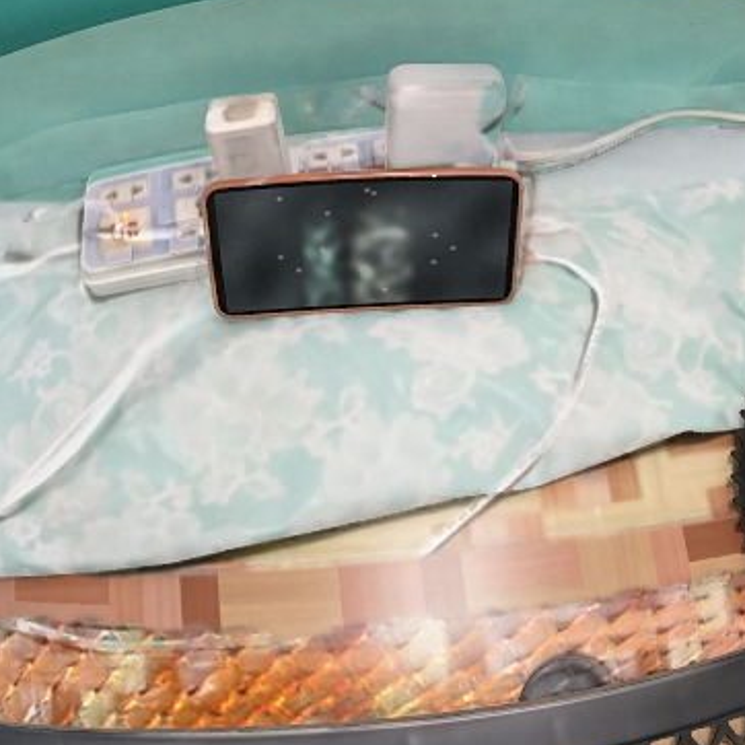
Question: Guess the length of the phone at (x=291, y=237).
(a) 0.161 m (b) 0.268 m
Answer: a

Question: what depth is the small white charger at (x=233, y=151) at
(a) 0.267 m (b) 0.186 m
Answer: a

